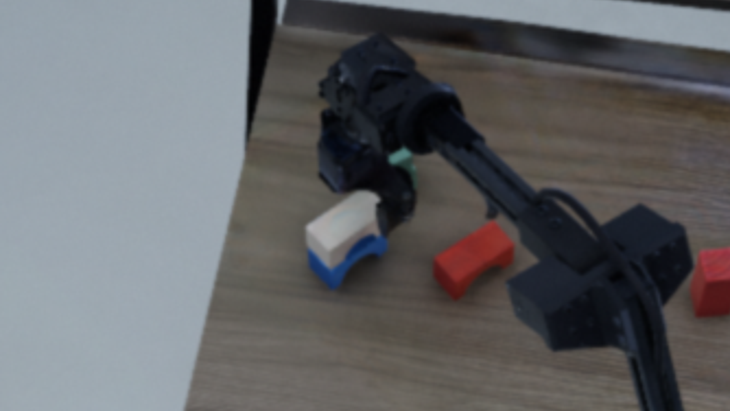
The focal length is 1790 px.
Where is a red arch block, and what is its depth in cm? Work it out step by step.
Location: (499, 250)
Edge pixels: (439, 282), (508, 236)
Size in pixels = √((508 - 439)² + (282 - 236)²) = 83 px
Physical size ≈ 6.7 cm
Depth = focal length · physical size / size in pixels = 1790 · 6.7 / 83 = 144.5 cm
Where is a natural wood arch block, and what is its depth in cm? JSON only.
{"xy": [357, 208], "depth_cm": 141.7}
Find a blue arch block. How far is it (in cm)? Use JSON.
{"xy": [337, 274], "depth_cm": 143.6}
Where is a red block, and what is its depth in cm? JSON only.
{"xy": [713, 289], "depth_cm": 141.1}
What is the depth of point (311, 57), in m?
1.550
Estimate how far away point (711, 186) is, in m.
1.506
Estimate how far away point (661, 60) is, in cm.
155.2
